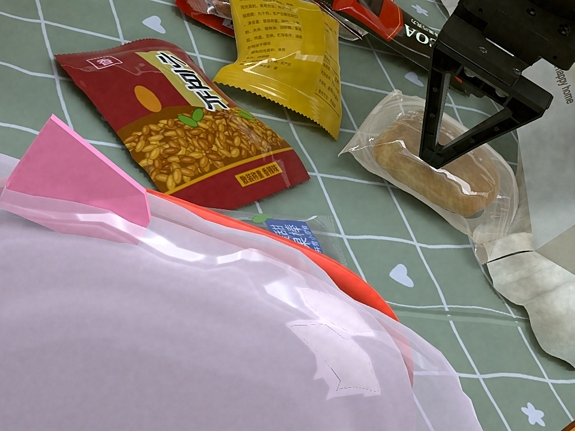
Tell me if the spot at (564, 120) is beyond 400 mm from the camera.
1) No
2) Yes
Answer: 2
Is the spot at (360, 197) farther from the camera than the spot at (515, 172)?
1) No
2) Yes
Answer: 1
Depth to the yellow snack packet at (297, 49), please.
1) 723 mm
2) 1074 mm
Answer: 1
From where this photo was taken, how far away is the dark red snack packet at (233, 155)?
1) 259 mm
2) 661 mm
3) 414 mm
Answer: 2
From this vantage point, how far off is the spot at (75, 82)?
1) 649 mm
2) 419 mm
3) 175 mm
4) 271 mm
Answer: 1
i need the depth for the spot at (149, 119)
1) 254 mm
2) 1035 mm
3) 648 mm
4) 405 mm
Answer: 3
